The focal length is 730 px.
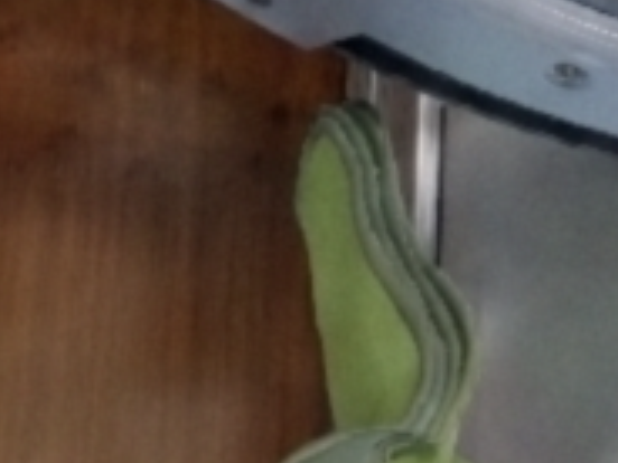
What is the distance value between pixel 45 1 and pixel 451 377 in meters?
0.159

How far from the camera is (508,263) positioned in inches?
8.15

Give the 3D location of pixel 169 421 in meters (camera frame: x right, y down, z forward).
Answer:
(-0.038, 0.054, 0.218)

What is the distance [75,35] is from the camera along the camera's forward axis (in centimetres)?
20.3

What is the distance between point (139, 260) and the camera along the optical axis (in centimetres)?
21.3

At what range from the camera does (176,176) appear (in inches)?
8.65

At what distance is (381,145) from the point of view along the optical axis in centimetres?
12.4

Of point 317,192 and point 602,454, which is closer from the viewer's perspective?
point 317,192

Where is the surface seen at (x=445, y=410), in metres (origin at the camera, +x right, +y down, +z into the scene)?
(0.016, 0.021, 0.085)

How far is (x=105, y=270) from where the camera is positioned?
0.208 m

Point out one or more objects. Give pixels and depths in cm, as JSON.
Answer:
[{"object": "green cloth", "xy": [401, 447], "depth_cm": 8.1}]

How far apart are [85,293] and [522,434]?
12.4 centimetres

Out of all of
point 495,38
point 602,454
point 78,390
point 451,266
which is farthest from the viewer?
point 451,266

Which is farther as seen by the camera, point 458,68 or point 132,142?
point 132,142

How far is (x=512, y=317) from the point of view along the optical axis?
0.205 metres

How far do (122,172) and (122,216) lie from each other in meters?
0.012

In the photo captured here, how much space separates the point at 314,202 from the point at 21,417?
0.354 ft

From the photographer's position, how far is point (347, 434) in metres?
0.082
